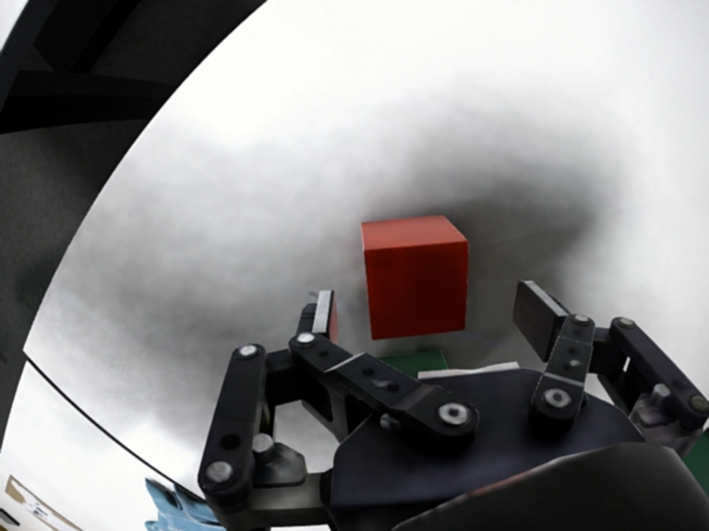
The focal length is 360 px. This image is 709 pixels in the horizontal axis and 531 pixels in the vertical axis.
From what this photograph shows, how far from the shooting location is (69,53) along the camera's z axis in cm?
65.2

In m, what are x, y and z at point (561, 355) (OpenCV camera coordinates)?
(0.059, 0.026, 0.087)

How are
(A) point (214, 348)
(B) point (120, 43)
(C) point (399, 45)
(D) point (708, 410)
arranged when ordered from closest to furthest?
(D) point (708, 410), (C) point (399, 45), (A) point (214, 348), (B) point (120, 43)

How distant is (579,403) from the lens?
0.066 metres

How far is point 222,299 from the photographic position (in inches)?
8.84

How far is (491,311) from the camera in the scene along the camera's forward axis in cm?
23.0

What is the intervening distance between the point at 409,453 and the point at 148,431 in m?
0.325

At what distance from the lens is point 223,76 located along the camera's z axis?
172 mm

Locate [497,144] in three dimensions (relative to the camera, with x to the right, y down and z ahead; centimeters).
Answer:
(8.3, -7.1, 18.8)

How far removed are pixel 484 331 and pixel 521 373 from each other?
15.5 centimetres

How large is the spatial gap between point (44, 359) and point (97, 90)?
43.6 cm

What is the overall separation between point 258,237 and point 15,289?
1.631m

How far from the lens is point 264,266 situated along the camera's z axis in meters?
0.216

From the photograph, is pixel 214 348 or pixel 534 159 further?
pixel 214 348

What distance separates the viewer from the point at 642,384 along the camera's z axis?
0.092 meters

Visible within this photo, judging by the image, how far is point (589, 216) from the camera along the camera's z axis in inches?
8.05

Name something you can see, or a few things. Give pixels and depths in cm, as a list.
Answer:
- red block [414, 276]: 16.6 cm

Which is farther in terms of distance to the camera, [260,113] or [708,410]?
[260,113]
